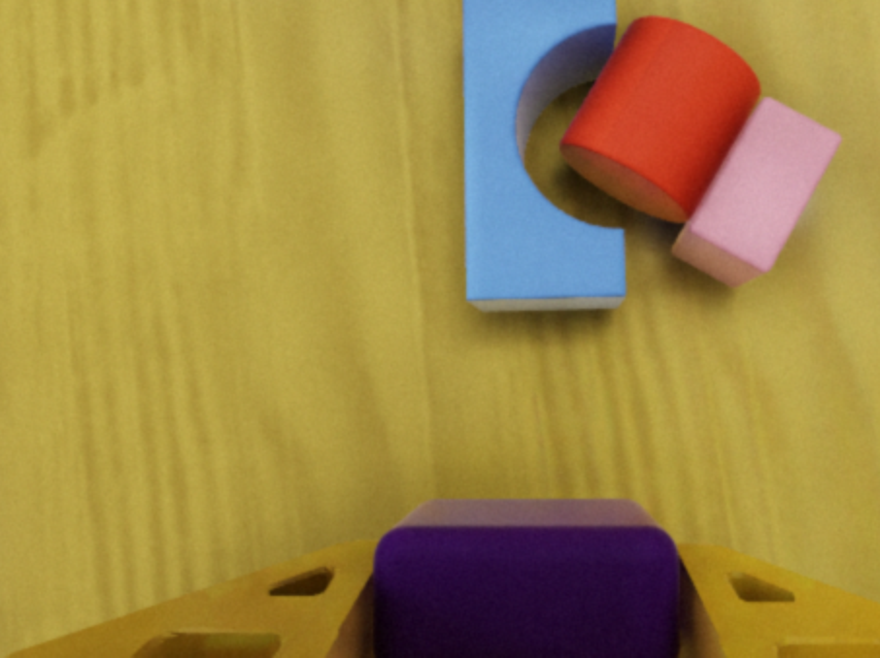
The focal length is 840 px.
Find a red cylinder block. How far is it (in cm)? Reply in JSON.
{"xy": [669, 142], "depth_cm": 14.6}
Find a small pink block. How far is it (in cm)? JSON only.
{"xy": [768, 150], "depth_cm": 14.5}
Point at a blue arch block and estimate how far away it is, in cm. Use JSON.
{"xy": [552, 45], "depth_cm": 14.9}
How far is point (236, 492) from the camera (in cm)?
17.0
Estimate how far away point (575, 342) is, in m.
0.171
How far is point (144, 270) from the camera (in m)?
0.176
